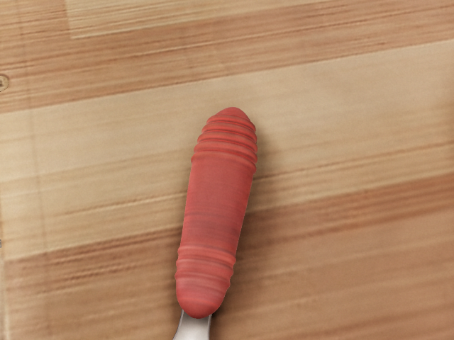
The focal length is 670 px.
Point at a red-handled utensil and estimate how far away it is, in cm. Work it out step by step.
Position in the image: (212, 258)
Endpoints: (183, 220), (241, 228)
Apparent size = √((241 - 183)² + (228 - 220)²) = 59 px
Actual size ≈ 1.9 cm
Depth = focal length · actual size / apparent size = 670 · 1.9 / 59 = 21.6 cm
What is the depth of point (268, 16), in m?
0.277
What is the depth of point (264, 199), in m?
0.236
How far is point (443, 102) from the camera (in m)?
0.258
